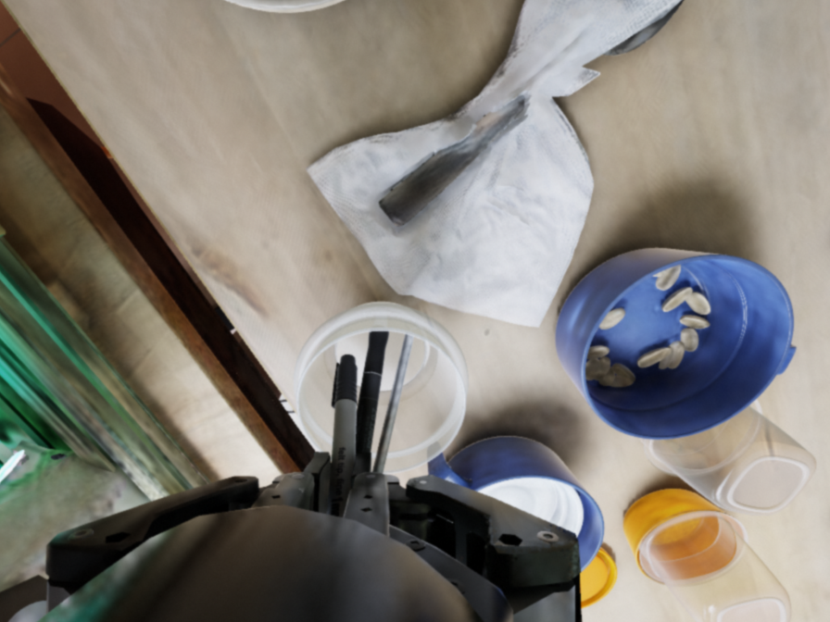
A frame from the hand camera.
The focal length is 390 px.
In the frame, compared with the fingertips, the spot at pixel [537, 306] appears higher.
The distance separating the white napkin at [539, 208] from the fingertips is 180 mm.
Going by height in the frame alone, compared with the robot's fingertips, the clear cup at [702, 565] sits lower.
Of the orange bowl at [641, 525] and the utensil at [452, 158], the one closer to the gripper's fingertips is the utensil.
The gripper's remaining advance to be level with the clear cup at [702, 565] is 67 mm.
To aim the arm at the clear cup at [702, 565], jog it 225 mm to the right and 80 mm down.
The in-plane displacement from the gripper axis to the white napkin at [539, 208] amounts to 109 mm to the right and 139 mm up.
